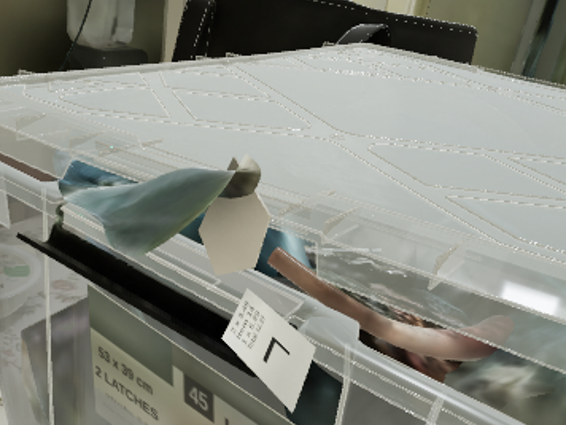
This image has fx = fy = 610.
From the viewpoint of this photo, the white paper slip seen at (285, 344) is 199 mm away.
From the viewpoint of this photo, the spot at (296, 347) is 199 mm away.
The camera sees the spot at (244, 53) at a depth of 815 mm.
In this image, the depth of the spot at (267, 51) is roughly 819 mm.
